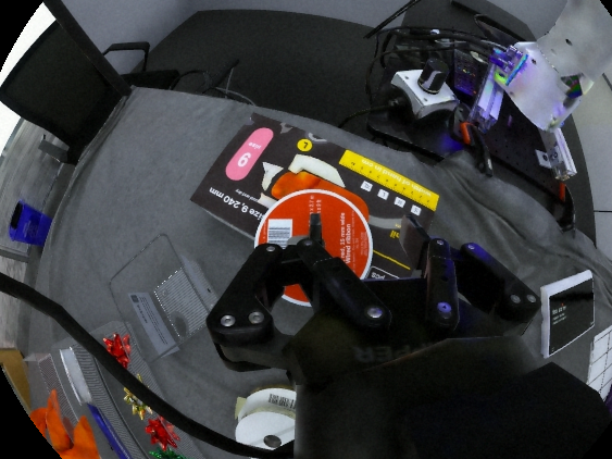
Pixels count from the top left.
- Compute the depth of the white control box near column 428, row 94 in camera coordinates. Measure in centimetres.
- Depth: 28.5 cm.
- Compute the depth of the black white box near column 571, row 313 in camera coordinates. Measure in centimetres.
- Depth: 21.8 cm.
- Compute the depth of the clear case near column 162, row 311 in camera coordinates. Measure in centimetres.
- Depth: 26.2 cm.
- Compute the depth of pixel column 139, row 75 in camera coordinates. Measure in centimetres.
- Depth: 75.7 cm.
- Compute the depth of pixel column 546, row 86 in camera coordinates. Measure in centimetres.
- Depth: 19.4 cm.
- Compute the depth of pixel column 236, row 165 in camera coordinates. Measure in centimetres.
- Depth: 25.1 cm.
